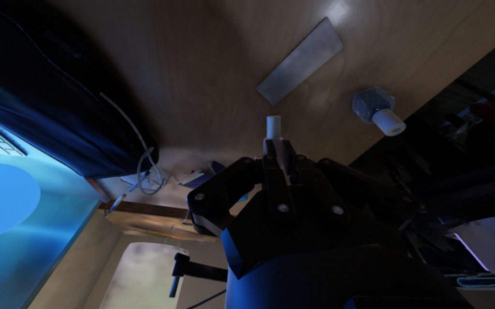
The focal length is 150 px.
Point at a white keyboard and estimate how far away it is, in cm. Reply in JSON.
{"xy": [8, 144], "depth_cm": 26.2}
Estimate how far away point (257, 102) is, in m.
0.211
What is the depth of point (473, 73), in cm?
85.3
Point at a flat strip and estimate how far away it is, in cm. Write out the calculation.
Location: (318, 45)
Endpoints: (291, 52), (312, 73)
Size in pixels = sqrt((312 - 291)^2 + (73 - 52)^2) = 30 px
True size ≈ 3.5 cm
Distance = focal length * true size / size in pixels = 150 * 3.5 / 30 = 17.5 cm
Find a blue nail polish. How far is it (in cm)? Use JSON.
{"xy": [370, 98], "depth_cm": 18.0}
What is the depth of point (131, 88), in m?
0.202
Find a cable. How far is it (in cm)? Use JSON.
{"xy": [139, 164], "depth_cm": 21.4}
